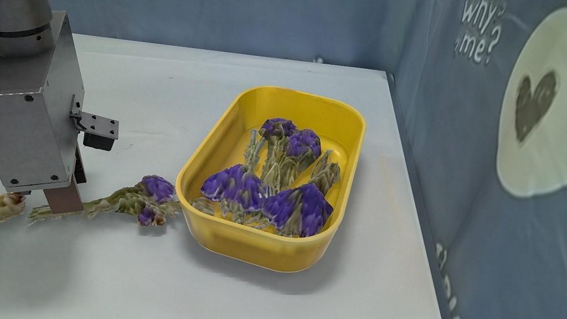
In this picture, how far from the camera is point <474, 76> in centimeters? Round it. 42 cm
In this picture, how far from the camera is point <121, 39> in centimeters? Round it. 77 cm
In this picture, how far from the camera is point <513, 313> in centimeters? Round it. 31 cm
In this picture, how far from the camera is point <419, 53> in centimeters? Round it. 61 cm
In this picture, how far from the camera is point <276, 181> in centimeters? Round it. 48 cm
